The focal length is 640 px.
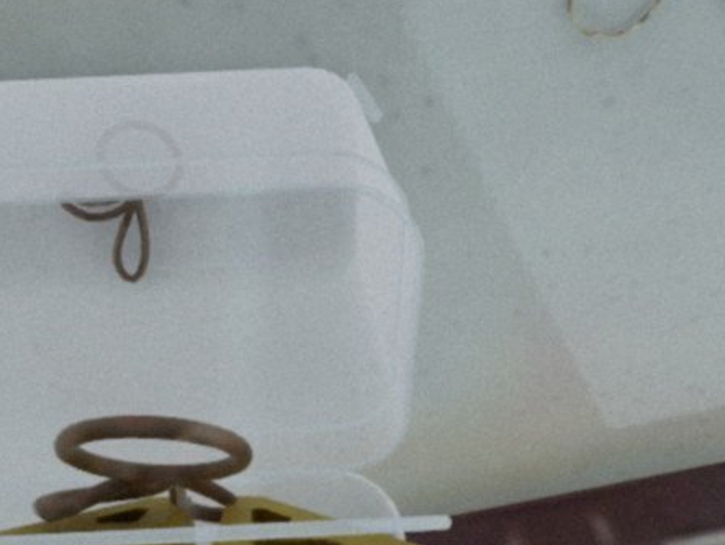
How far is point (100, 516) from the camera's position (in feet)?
0.25

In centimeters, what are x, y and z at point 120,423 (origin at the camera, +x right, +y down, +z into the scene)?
(-2.2, 1.4, 5.5)

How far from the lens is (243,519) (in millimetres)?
77

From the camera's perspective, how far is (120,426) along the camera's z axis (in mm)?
55

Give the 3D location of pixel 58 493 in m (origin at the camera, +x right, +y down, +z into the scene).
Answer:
(-0.038, 0.027, 0.074)

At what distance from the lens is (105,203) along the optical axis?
0.15m

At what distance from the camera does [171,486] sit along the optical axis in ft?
0.24

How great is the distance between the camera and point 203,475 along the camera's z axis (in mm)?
70

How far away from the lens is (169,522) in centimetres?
7.8

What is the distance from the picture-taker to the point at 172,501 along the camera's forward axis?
0.08 m

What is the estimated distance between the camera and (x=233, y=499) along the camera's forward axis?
8.3 centimetres

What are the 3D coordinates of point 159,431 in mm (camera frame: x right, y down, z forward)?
(-18, 14, 56)
